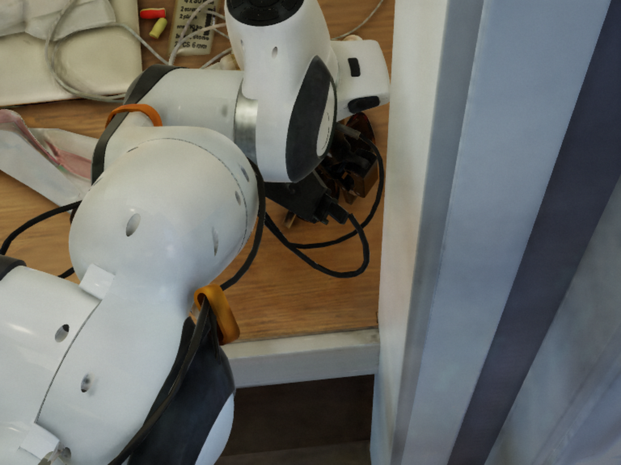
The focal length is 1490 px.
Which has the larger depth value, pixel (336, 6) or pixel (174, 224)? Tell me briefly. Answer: Pixel (336, 6) is more distant.
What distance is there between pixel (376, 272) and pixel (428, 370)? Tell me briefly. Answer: Close to 0.36 m.
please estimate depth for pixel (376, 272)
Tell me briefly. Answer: Maybe 1.57 m.
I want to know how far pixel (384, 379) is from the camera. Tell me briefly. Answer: Close to 1.54 m.
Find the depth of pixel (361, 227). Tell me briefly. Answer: Depth: 1.38 m.
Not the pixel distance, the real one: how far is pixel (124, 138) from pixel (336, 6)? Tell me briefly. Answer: approx 0.61 m
